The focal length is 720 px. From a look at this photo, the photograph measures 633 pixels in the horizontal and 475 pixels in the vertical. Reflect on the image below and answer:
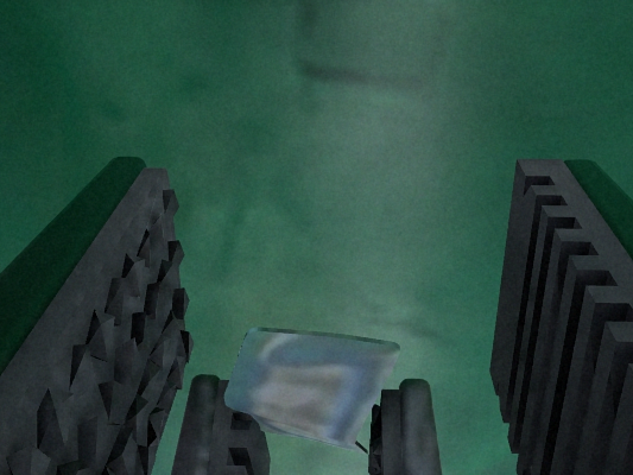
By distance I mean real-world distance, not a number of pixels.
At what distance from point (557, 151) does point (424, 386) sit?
0.304 feet

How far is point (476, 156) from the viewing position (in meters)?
0.159

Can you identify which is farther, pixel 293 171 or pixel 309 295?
pixel 309 295

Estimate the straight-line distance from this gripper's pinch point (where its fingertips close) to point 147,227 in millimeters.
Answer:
21

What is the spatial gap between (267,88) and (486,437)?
13.5 centimetres

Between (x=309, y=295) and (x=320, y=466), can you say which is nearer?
(x=309, y=295)

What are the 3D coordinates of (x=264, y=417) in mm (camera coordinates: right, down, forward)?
(-6, 20, 79)

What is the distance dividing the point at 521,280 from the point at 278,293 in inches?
5.10

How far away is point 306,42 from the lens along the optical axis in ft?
0.470

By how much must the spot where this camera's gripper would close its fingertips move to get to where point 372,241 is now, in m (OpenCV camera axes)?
(0.011, -0.002, 0.104)

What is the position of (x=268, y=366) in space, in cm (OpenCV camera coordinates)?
(-0.5, 1.3, 7.3)

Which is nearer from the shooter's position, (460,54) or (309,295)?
(460,54)

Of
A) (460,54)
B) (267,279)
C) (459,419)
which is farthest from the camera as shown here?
(459,419)

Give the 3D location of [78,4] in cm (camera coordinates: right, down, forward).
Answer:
(-4.7, -4.6, 14.0)

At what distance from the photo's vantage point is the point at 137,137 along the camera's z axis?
15.9 centimetres

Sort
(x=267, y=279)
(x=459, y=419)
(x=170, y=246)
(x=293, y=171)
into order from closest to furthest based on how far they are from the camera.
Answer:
(x=170, y=246) < (x=293, y=171) < (x=267, y=279) < (x=459, y=419)

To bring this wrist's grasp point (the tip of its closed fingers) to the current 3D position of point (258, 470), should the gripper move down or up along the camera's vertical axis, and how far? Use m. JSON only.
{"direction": "down", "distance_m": 0.025}

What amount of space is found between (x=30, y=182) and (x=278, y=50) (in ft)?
0.228

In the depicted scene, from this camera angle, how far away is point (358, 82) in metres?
0.148

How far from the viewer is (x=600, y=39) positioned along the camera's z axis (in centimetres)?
14.0

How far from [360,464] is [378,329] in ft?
0.215

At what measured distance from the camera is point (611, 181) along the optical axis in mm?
61

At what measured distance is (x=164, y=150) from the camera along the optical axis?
0.529ft

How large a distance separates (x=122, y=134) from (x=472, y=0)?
7.9 cm

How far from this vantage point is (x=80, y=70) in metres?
0.149

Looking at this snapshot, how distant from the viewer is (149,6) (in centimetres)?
14.0

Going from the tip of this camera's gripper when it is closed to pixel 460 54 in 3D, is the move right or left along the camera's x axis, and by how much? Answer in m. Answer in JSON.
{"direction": "right", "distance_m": 0.026}
